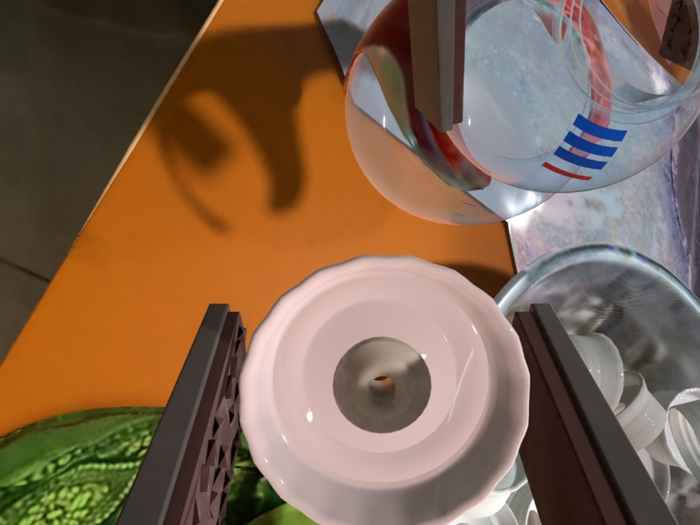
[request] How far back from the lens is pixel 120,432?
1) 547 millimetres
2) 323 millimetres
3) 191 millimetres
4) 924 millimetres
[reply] 3) 191 millimetres
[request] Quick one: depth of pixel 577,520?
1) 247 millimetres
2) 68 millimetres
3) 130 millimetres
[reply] 2) 68 millimetres
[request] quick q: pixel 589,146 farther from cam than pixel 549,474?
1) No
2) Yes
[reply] 2) Yes
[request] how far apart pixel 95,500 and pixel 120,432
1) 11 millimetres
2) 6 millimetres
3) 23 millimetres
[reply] 3) 23 millimetres
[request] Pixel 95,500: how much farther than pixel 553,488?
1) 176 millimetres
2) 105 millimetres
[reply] 2) 105 millimetres
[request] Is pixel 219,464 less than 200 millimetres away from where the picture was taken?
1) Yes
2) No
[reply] 1) Yes
